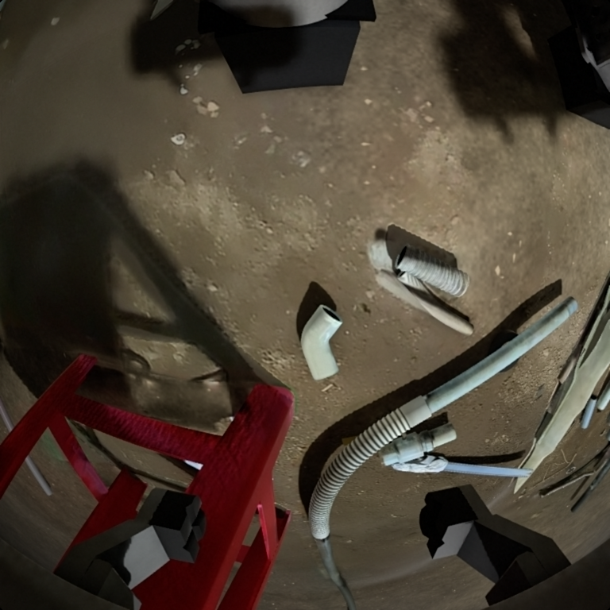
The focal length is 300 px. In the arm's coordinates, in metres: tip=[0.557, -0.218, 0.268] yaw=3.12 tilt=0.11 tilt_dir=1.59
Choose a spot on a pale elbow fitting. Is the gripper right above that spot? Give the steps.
Pale elbow fitting: pixel (322, 331)
Going straight down, the gripper lands at: (305, 287)
Error right in the image ≈ 0.020 m
Error up in the image ≈ -0.045 m
Image right, in the arm's axes = (cos(yaw), sin(yaw)) = (cos(3.12), sin(3.12)) = (-1.000, 0.022)
Image up, in the arm's axes = (-sin(yaw), cos(yaw)) = (-0.022, -1.000)
Move = error right × image right + error up × image up = 0.020 × (-1.000, 0.022) + (-0.045) × (-0.022, -1.000) = (-0.019, 0.045) m
New position = tip + move = (0.557, -0.218) + (-0.019, 0.045) = (0.538, -0.173) m
Distance to move = √((-0.019)² + 0.045²) = 0.049 m
Lined up (within 0.02 m)? 0.049 ≥ 0.02, so no
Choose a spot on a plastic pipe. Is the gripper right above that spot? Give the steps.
Plastic pipe: pixel (507, 355)
Going straight down, the gripper lands at: (305, 287)
Error right in the image ≈ 0.300 m
Error up in the image ≈ -0.088 m
Image right, in the arm's axes = (cos(yaw), sin(yaw)) = (cos(3.12), sin(3.12)) = (-1.000, 0.022)
Image up, in the arm's axes = (-sin(yaw), cos(yaw)) = (-0.022, -1.000)
Move = error right × image right + error up × image up = 0.300 × (-1.000, 0.022) + (-0.088) × (-0.022, -1.000) = (-0.298, 0.095) m
New position = tip + move = (0.557, -0.218) + (-0.298, 0.095) = (0.259, -0.123) m
Distance to move = √((-0.298)² + 0.095²) = 0.313 m
Lined up (within 0.02 m)? 0.313 ≥ 0.02, so no
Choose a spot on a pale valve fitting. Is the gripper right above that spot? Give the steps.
Pale valve fitting: pixel (403, 445)
Going straight down, the gripper lands at: (305, 287)
Error right in the image ≈ 0.150 m
Error up in the image ≈ -0.235 m
Image right, in the arm's axes = (cos(yaw), sin(yaw)) = (cos(3.12), sin(3.12)) = (-1.000, 0.022)
Image up, in the arm's axes = (-sin(yaw), cos(yaw)) = (-0.022, -1.000)
Move = error right × image right + error up × image up = 0.150 × (-1.000, 0.022) + (-0.235) × (-0.022, -1.000) = (-0.145, 0.238) m
New position = tip + move = (0.557, -0.218) + (-0.145, 0.238) = (0.412, 0.020) m
Distance to move = √((-0.145)² + 0.238²) = 0.279 m
Lined up (within 0.02 m)? 0.279 ≥ 0.02, so no
